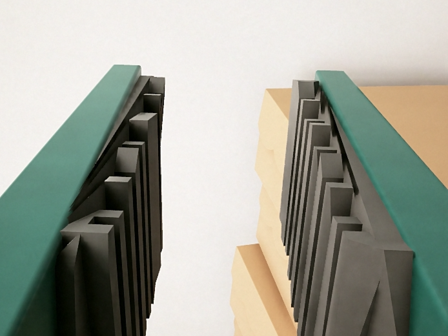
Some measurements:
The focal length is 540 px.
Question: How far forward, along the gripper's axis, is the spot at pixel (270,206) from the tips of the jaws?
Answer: About 30.8 centimeters

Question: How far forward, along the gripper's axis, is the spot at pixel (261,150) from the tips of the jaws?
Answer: About 32.0 centimeters

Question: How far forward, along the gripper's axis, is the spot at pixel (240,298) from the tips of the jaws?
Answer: About 29.7 centimeters

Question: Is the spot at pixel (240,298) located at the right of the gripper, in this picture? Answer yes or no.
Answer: Yes

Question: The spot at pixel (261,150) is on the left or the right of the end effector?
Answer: Right

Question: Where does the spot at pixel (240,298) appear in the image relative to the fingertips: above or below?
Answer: Below

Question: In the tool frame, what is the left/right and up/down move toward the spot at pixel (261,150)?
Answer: Right: 3.3 centimeters, then down: 14.8 centimeters

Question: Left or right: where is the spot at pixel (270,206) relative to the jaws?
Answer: Right

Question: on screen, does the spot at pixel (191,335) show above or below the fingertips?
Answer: Below

